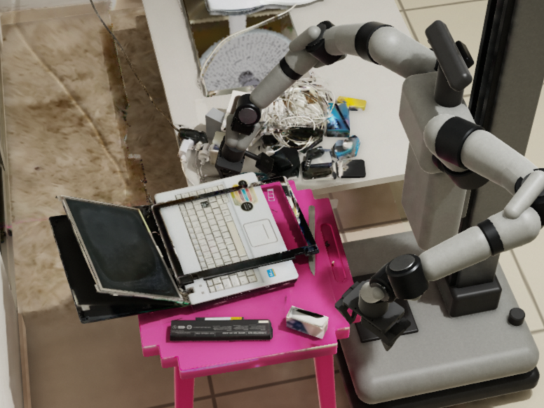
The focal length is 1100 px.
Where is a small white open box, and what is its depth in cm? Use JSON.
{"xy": [313, 322], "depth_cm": 241.3}
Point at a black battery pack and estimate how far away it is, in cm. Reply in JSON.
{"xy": [204, 325], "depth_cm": 238.3}
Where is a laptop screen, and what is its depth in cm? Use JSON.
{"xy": [127, 274], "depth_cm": 236.1}
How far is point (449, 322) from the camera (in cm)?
277.3
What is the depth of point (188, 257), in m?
2.48
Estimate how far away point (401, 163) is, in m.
2.98
